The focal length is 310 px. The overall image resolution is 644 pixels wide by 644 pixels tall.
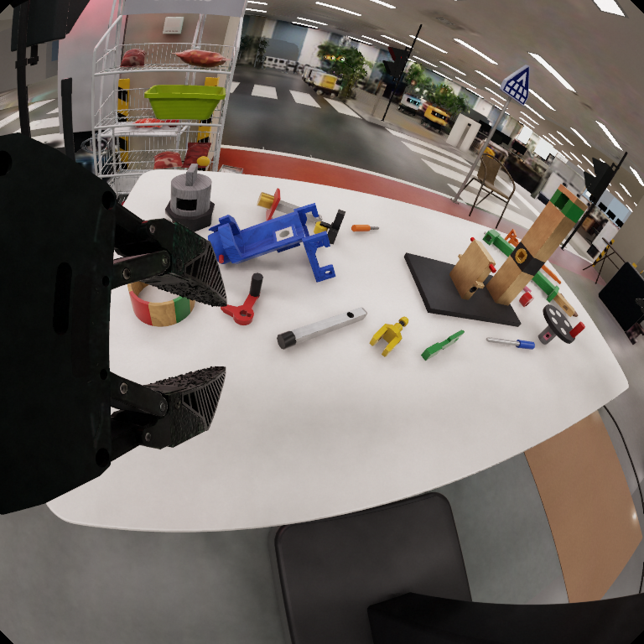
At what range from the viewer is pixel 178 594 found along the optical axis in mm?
582

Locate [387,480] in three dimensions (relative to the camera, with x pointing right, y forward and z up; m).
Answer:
(0.062, 0.261, -0.150)

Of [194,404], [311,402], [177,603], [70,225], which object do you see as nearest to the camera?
[70,225]

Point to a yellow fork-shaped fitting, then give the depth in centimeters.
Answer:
(388, 330), 35.9 centimeters

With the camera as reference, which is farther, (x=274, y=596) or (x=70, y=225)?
(x=274, y=596)

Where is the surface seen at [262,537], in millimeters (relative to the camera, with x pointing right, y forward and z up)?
(-188, 787, -674)

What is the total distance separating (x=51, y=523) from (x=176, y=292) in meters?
1.099

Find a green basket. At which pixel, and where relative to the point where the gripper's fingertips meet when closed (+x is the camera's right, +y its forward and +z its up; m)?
[189,98], offset (-0.524, 0.827, 1.006)

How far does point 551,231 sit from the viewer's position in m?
0.380

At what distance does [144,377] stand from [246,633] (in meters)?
0.922

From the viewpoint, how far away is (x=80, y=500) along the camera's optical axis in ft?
0.540

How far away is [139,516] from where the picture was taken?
0.585 ft

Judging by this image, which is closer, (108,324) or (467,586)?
(108,324)

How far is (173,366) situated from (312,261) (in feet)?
0.672

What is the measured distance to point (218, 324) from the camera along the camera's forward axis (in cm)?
32.0

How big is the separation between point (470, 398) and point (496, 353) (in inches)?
4.90

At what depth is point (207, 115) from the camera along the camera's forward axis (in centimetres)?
114.3

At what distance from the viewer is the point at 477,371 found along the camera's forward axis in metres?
0.390

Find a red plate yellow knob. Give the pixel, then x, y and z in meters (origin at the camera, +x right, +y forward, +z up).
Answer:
[263,197], at (-0.091, 0.447, 0.194)

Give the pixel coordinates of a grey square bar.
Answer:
(305, 330)

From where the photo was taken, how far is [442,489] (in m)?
1.043
